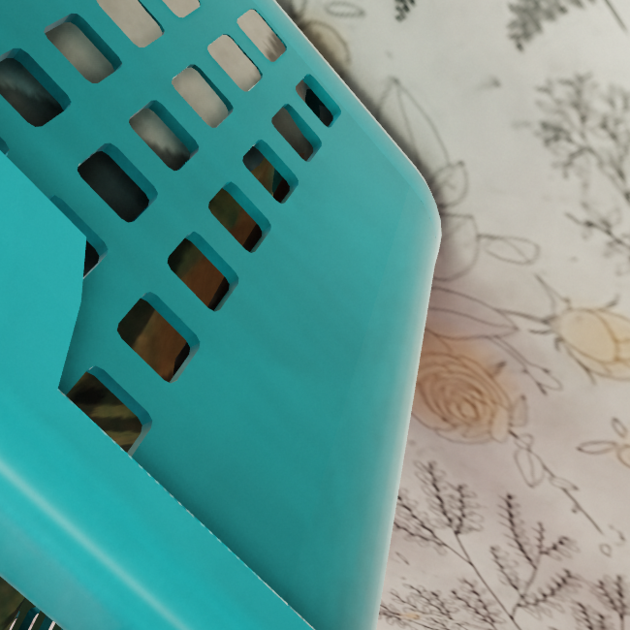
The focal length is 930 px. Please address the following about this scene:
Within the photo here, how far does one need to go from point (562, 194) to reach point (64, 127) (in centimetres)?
8.5

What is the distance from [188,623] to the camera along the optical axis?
0.209 ft

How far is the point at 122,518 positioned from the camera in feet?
0.20

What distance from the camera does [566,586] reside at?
221 mm

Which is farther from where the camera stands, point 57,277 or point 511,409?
point 511,409

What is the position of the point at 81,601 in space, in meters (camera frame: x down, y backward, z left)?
(0.020, -0.066, 0.016)

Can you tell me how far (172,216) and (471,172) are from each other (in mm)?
69

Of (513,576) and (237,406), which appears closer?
(237,406)

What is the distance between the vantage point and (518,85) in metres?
0.14

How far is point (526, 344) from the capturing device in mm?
176

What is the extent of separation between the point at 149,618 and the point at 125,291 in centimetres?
3.7

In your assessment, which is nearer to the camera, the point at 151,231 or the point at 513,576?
the point at 151,231

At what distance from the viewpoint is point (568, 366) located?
17.5 centimetres

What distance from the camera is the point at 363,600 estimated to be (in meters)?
0.10

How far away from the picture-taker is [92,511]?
0.202 ft

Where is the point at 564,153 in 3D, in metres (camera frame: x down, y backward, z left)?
(-0.026, -0.145, -0.039)

